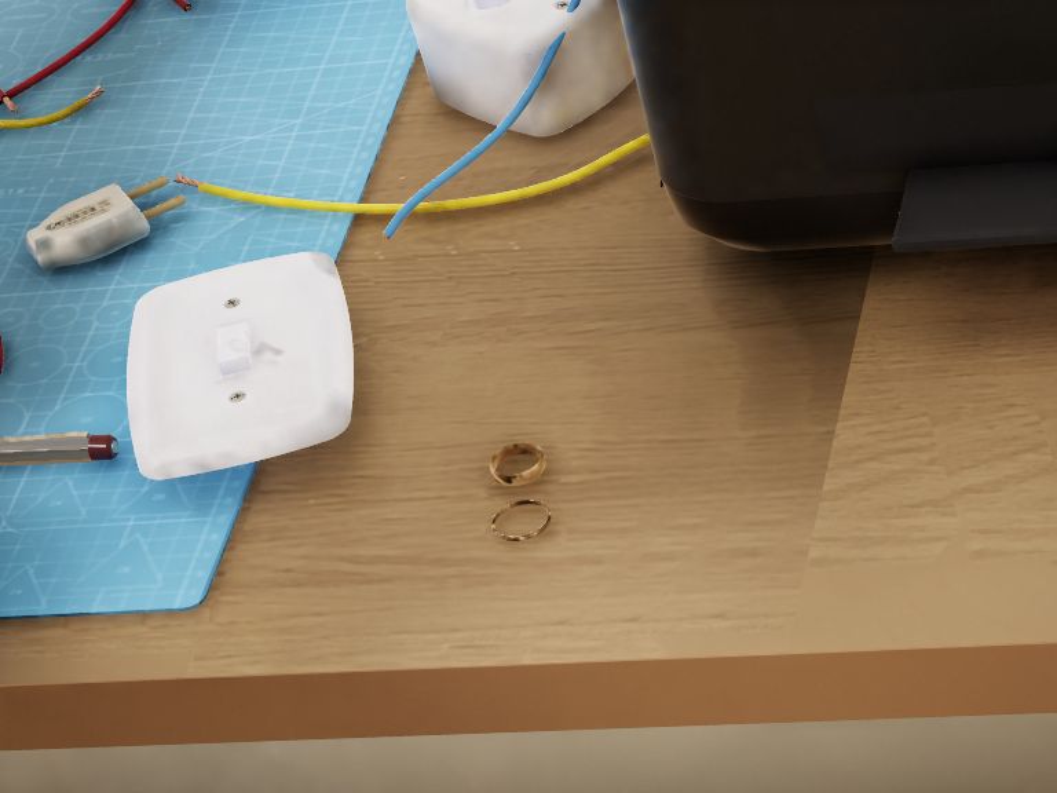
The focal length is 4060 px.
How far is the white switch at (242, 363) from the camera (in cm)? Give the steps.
Actual span ≈ 8.5 cm
Edge pixels: (126, 387), (352, 342)
Span in the image = √((352 − 126)² + (387 − 342)²) = 230 px
Depth = focal length × actual span ÷ span in the image = 4060 × 8.5 ÷ 230 = 150.0 cm
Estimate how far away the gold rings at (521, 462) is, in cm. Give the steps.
Actual span ≈ 2.0 cm
Edge pixels: (490, 469), (544, 458)
Span in the image = √((544 − 490)² + (469 − 458)²) = 55 px
Depth = focal length × actual span ÷ span in the image = 4060 × 2.0 ÷ 55 = 147.6 cm
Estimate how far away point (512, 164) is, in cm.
160.2
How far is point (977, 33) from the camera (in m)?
1.401
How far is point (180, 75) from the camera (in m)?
1.713
